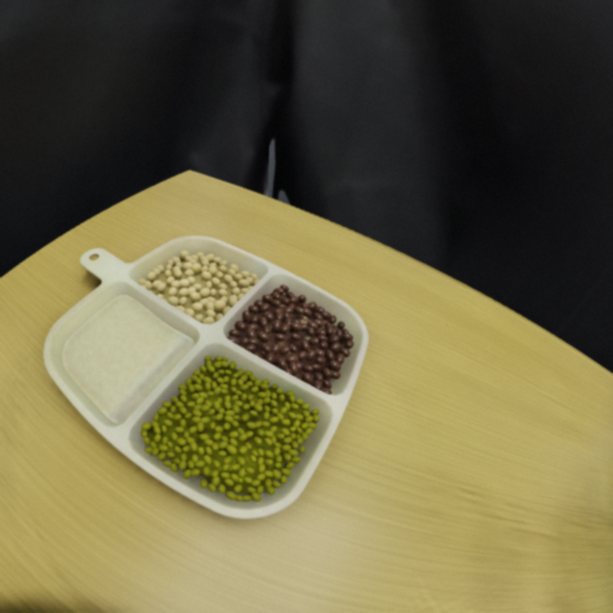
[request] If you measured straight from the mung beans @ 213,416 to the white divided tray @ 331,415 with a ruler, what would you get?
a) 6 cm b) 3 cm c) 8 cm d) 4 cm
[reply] a) 6 cm
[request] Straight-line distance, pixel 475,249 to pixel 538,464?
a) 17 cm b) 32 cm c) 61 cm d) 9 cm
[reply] c) 61 cm
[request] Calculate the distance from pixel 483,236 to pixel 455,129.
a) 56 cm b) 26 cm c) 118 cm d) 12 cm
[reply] b) 26 cm
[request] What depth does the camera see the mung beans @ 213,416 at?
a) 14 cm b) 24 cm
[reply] a) 14 cm
